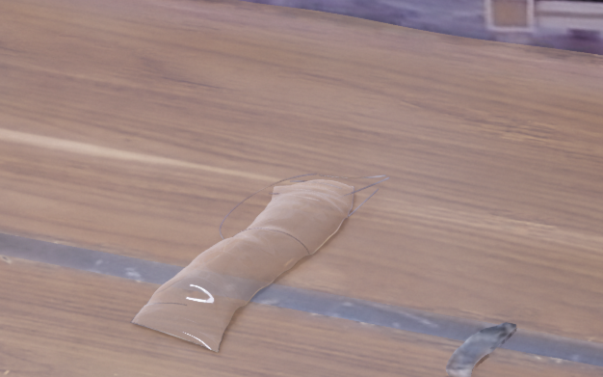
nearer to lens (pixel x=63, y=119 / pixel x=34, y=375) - pixel x=34, y=375
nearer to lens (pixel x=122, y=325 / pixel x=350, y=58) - pixel x=122, y=325
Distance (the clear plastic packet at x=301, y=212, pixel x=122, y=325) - 0.1m
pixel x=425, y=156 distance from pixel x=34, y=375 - 0.3m
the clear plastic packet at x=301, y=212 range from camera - 1.2m
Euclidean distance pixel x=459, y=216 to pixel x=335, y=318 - 0.1m
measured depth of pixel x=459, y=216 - 1.2m
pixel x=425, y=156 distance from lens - 1.3m
